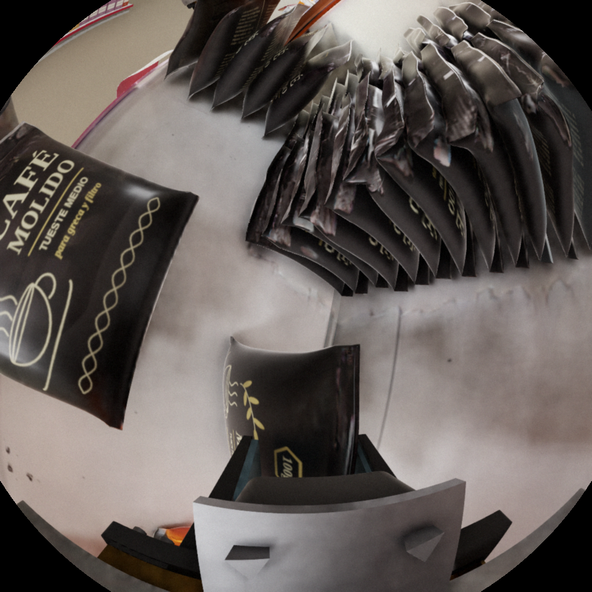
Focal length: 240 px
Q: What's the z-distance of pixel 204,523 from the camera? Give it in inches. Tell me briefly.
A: Pixel 204,523 has a depth from the camera of 0.5 in.
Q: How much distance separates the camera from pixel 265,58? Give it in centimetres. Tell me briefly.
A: In this image, the depth of pixel 265,58 is roughly 13.4 cm.
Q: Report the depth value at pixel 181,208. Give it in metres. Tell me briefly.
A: Along the camera's viewing axis, pixel 181,208 is 0.098 m out.
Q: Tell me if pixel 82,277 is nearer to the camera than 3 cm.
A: No
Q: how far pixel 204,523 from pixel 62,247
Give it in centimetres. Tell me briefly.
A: The real-world distance between pixel 204,523 and pixel 62,247 is approximately 9.5 cm.
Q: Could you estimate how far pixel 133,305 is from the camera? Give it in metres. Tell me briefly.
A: Pixel 133,305 sits 0.080 m from the camera.
